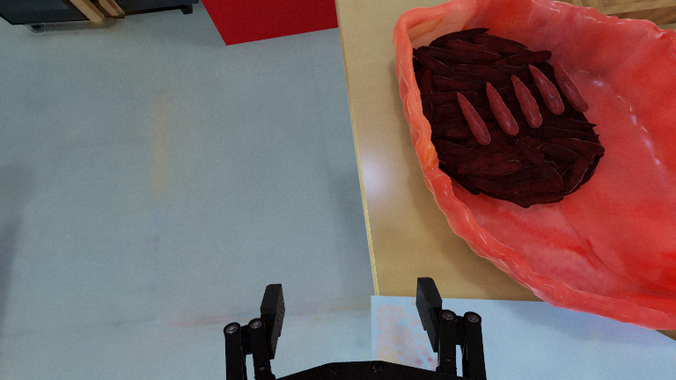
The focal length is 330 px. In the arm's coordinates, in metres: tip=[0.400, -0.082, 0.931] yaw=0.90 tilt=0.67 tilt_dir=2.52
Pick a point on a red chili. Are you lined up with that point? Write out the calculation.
Red chili: pixel (477, 130)
Going straight down, the gripper lands at: (355, 278)
Error right in the picture ≈ 0.108 m
Error up in the picture ≈ 0.118 m
Picture right, in the arm's axes = (cos(yaw), sin(yaw)) = (cos(0.90), sin(0.90)) = (0.622, 0.783)
Picture up, in the arm's axes = (-sin(yaw), cos(yaw)) = (-0.783, 0.622)
Move = error right × picture right + error up × picture up = 0.108 × (0.622, 0.783) + 0.118 × (-0.783, 0.622) = (-0.025, 0.158) m
New position = tip + move = (0.400, -0.082) + (-0.025, 0.158) = (0.375, 0.076) m
Distance to move = √((-0.025)² + 0.158²) = 0.160 m
Lined up (within 0.02 m)? 0.160 ≥ 0.02, so no
